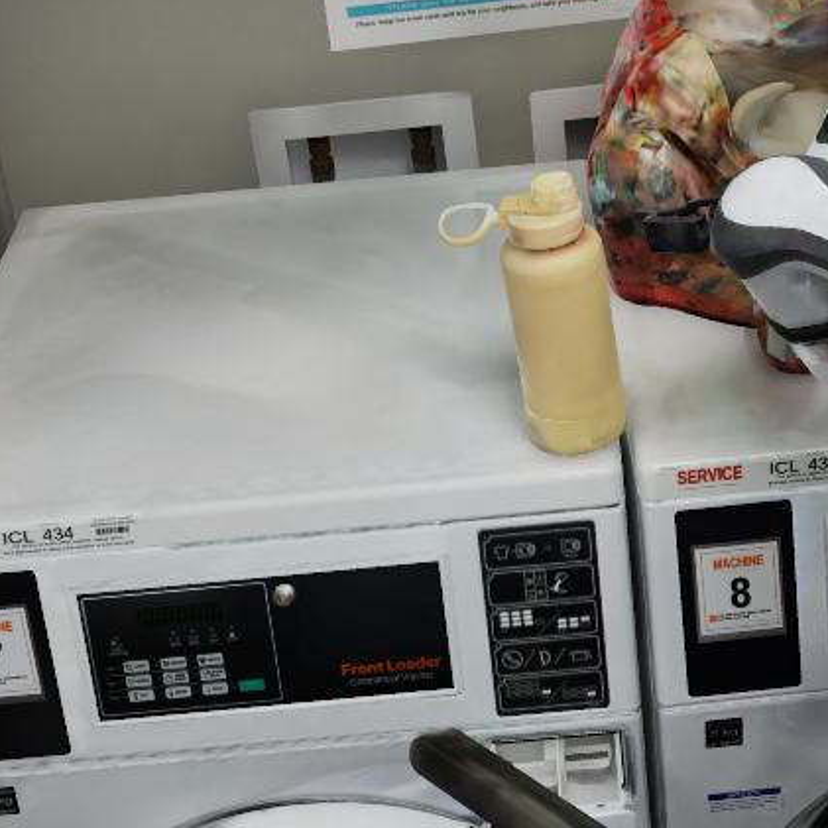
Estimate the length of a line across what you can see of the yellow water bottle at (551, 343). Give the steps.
True size ≈ 9.0 cm
Edge pixels: (515, 349), (615, 333)
Size in pixels = √((615 - 515)² + (349 - 333)²) = 101 px
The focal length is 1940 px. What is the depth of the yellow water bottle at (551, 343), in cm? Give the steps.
Distance from the camera = focal length · true size / size in pixels = 1940 · 9.0 / 101 = 172.9 cm
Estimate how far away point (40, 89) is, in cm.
234.7
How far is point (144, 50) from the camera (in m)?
2.336
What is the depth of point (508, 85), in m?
2.403
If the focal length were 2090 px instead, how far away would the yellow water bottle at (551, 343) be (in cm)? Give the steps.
Distance from the camera = focal length · true size / size in pixels = 2090 · 9.0 / 101 = 186.2 cm
